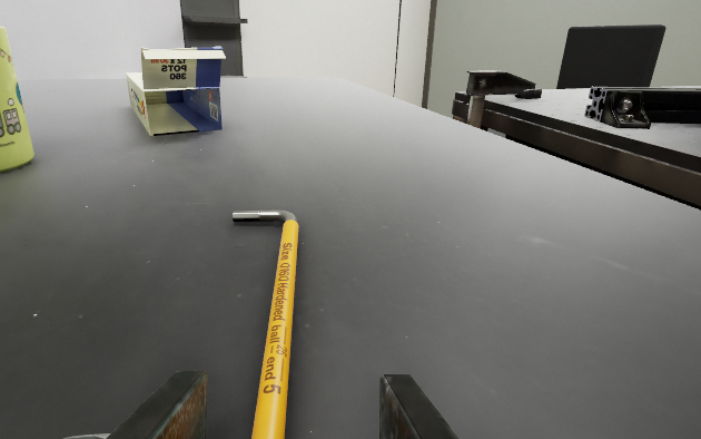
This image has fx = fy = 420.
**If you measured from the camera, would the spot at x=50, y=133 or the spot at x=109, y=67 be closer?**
spot at x=50, y=133

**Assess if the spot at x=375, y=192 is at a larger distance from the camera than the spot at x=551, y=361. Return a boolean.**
true

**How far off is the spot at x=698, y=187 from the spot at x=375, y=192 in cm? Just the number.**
22.9

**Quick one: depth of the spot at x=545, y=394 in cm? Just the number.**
12.5

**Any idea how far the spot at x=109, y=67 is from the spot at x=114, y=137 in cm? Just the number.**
107.2

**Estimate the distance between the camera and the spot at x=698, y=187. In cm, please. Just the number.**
31.4

